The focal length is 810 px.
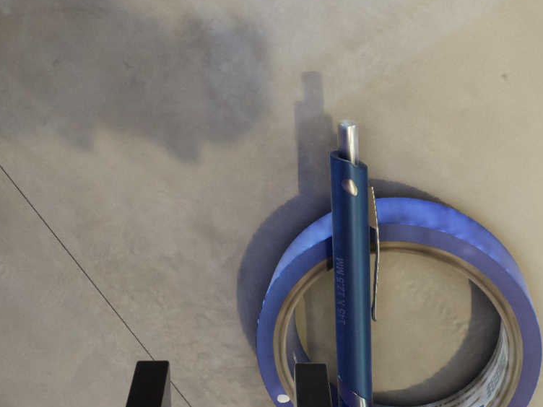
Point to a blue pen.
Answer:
(355, 221)

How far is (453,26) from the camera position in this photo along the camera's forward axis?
259 mm

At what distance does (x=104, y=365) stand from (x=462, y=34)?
0.19 metres

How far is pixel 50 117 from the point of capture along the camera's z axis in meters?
0.29

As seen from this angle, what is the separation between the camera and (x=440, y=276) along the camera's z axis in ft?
0.95

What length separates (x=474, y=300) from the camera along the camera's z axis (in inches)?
11.44

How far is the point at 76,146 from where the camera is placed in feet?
0.97

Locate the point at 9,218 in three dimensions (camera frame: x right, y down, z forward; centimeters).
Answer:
(-10.0, 0.6, 31.0)

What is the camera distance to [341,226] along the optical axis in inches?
9.85

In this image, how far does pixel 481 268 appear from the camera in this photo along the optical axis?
0.849 ft

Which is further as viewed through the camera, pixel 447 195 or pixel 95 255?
pixel 95 255

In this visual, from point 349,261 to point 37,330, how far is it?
14.2 centimetres

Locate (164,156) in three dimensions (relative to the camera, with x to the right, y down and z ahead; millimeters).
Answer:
(-38, -17, 291)

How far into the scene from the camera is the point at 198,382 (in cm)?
32.2

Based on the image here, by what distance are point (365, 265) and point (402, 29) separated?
77 mm

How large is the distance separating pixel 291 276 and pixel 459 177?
0.07 m

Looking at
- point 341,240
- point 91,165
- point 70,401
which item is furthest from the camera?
point 70,401

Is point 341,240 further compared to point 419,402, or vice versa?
point 419,402
